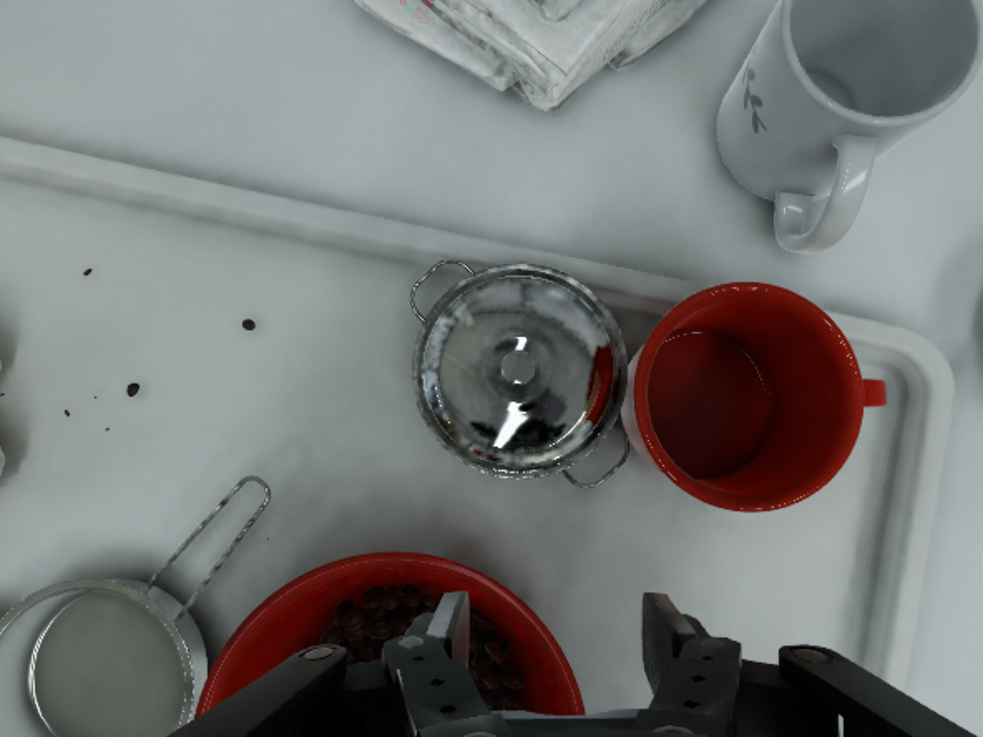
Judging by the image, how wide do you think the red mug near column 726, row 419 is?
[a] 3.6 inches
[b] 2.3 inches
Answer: [a] 3.6 inches
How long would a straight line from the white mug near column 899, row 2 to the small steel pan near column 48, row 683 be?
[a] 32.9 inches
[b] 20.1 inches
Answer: [b] 20.1 inches
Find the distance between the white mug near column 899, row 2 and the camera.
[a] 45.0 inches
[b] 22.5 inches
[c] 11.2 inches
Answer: [c] 11.2 inches
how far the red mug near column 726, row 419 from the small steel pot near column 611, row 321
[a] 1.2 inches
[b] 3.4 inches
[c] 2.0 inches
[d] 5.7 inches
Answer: [b] 3.4 inches
